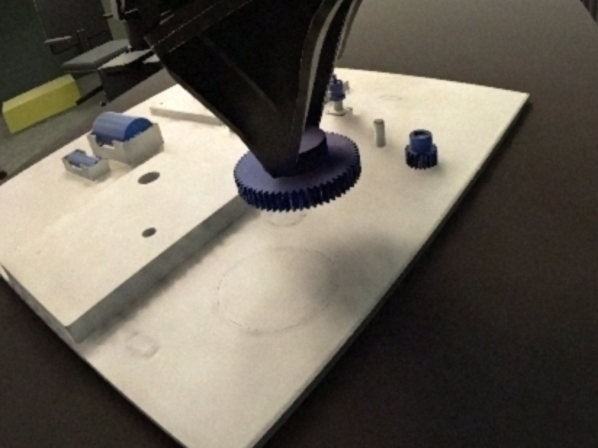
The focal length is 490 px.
**Question:** What's the distance from my viewpoint to the large blue gear @ <315, 167>?
1: 459 millimetres
2: 223 millimetres
3: 943 millimetres
**Answer:** 2

**Question:** depth of point <140, 255>
1: 468 millimetres
2: 258 millimetres
**Answer:** 2

**Question:** What distance is the large blue cylinder @ <109, 132> from the camera at?
1: 758 millimetres
2: 395 millimetres
3: 206 millimetres
**Answer:** 2

**Question:** I'd like the distance from the camera to point <439, 421>.
1: 737 millimetres
2: 361 millimetres
3: 86 millimetres
4: 176 millimetres
**Answer:** 4

**Question:** What's the depth to point <21, 355>?
1: 1091 millimetres
2: 110 millimetres
3: 508 millimetres
4: 237 millimetres
**Answer:** 4

